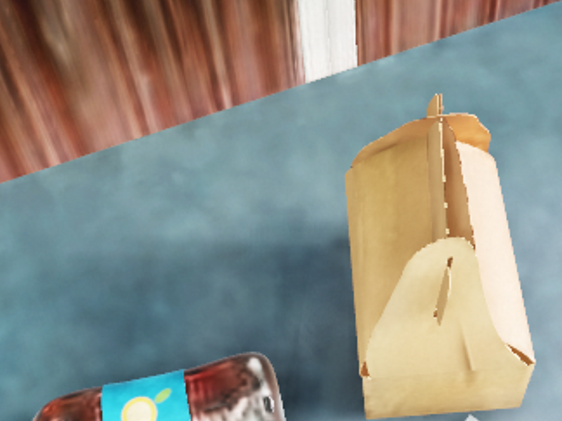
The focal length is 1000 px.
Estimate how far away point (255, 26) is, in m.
1.007
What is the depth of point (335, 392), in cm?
54.5
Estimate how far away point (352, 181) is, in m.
0.542
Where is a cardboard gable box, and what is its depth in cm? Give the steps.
Location: (458, 359)
Edge pixels: (426, 107), (450, 412)
Size in the image = sqrt((450 - 426)^2 + (412 - 107)^2) = 306 px
Physical size: about 15.8 cm
Distance from the camera = focal length * physical size / size in the image = 1000 * 15.8 / 306 = 51.6 cm
